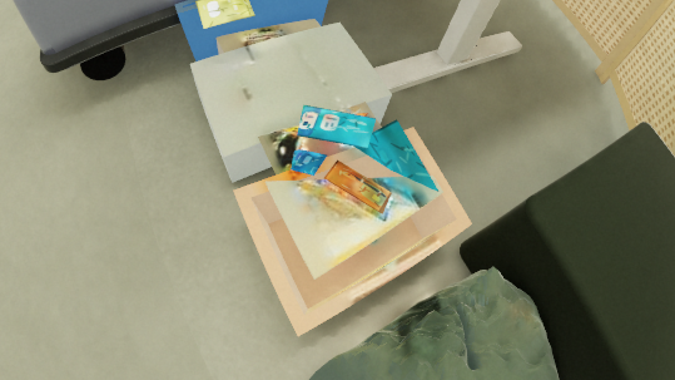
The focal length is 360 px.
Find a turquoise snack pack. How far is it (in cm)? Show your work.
Position in the image: (363, 126)
Endpoints: (300, 120), (371, 133)
Size in the image = √((371 - 300)² + (133 - 120)²) = 72 px
Actual size ≈ 11.5 cm
Distance = focal length · actual size / size in the image = 360 · 11.5 / 72 = 57.5 cm
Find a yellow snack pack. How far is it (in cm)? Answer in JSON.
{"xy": [207, 6], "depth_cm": 62.4}
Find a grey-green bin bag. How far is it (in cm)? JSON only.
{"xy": [472, 330], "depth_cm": 44.8}
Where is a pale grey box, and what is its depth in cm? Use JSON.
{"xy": [273, 78], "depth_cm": 69.3}
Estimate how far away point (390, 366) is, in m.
0.434
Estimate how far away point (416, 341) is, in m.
0.432
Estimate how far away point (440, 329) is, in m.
0.448
